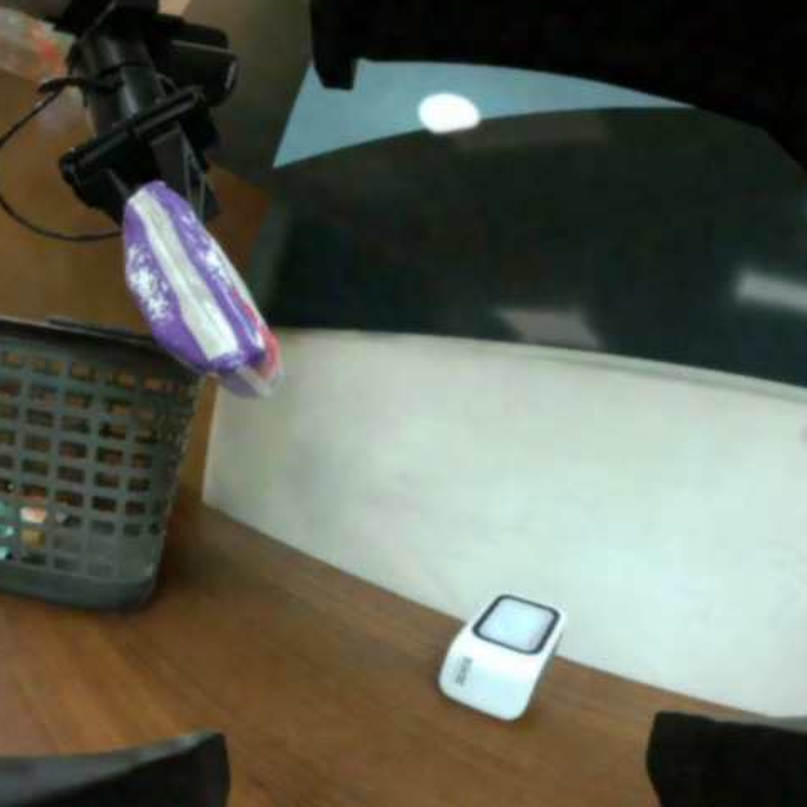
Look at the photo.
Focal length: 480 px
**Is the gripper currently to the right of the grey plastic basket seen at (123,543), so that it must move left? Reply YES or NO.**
YES

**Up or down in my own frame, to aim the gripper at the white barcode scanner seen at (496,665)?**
down

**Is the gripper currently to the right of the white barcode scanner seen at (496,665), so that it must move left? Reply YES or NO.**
NO

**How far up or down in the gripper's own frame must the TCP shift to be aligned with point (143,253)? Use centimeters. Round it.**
17 centimeters up

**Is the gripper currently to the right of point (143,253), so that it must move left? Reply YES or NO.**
YES

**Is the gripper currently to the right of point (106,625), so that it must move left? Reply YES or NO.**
YES

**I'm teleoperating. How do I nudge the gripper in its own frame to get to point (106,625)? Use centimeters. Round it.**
29 centimeters left, 10 centimeters down, 31 centimeters forward

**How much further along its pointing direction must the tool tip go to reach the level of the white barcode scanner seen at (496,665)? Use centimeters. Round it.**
33 centimeters

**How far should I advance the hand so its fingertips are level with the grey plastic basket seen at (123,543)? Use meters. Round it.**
0.32 meters

